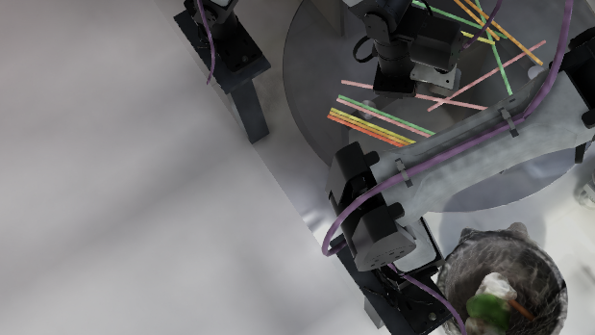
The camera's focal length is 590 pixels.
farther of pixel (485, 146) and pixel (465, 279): pixel (465, 279)
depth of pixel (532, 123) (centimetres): 48.2
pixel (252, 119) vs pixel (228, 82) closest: pixel (228, 82)
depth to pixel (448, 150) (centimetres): 49.4
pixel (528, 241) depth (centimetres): 113.5
